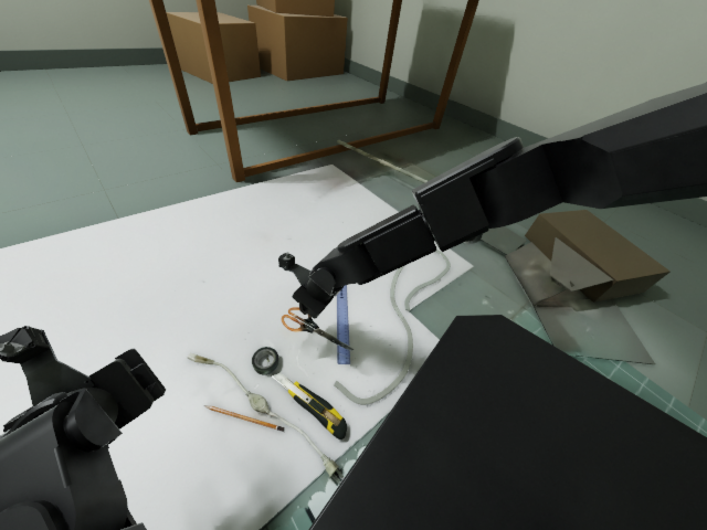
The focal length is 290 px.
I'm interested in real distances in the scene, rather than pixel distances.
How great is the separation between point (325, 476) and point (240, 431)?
0.182 meters

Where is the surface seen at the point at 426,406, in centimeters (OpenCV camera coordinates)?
(10.1, 19.4, 39.7)

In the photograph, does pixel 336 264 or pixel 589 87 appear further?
pixel 589 87

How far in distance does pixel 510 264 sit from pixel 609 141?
2.539 feet

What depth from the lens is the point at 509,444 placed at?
1.233ft

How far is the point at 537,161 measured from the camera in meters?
0.387

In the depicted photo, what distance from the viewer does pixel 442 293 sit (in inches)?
34.23

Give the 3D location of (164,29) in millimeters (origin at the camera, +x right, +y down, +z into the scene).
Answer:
(-733, -912, 1122)

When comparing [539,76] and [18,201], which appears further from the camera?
[539,76]

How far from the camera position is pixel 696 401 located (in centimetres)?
71.3

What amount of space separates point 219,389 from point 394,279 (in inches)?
20.90

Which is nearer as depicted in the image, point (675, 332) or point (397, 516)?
point (397, 516)

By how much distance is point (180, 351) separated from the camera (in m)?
0.654

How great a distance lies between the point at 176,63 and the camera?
1.207 metres

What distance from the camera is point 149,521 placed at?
18.05 inches

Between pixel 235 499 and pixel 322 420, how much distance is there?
183 millimetres

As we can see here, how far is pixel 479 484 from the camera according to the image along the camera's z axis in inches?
13.46

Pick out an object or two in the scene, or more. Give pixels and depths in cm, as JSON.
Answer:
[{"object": "long curved strip", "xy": [388, 391], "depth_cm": 63.7}, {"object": "dark tape roll", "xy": [261, 352], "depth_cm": 65.4}, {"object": "open cardboard box", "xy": [561, 253], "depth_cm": 91.4}, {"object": "white power cord", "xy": [261, 404], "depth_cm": 57.9}]
